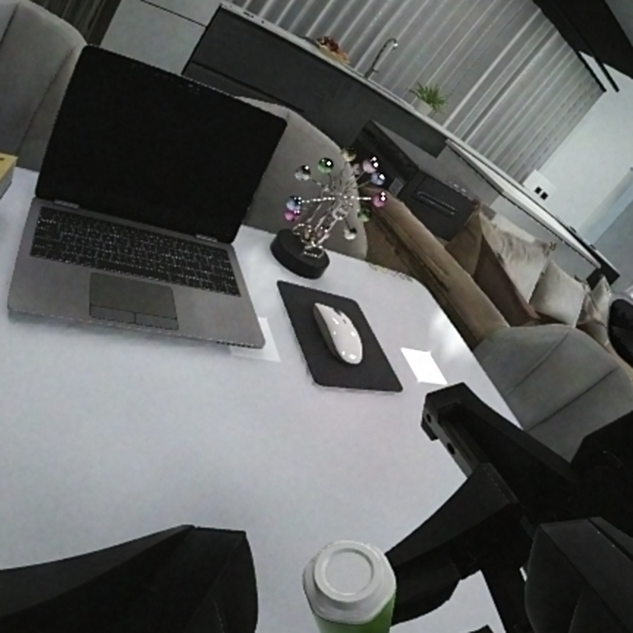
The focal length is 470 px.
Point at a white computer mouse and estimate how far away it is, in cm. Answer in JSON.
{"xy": [346, 337], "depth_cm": 62.5}
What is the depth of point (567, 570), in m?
0.06
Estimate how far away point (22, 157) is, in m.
0.63
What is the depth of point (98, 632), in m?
0.04
